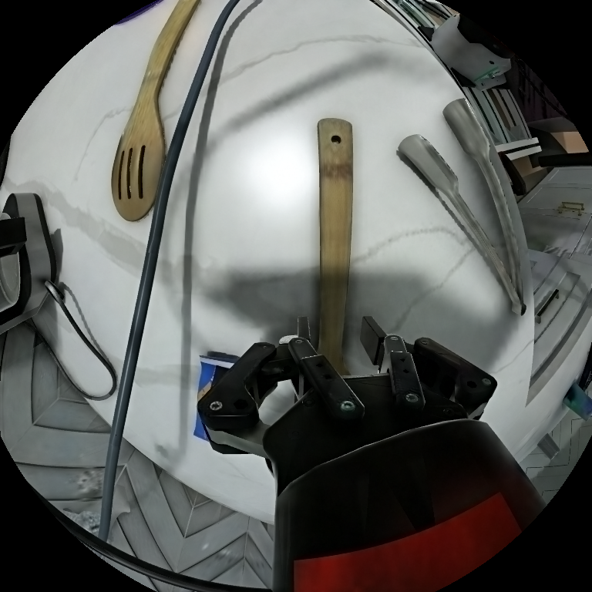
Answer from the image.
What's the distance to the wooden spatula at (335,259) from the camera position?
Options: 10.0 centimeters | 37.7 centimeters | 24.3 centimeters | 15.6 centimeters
15.6 centimeters
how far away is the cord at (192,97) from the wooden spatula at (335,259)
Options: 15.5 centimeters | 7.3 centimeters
15.5 centimeters
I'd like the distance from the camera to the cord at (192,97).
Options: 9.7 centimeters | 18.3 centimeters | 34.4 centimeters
9.7 centimeters
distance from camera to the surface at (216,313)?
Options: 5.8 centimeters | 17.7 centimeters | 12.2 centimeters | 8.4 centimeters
17.7 centimeters
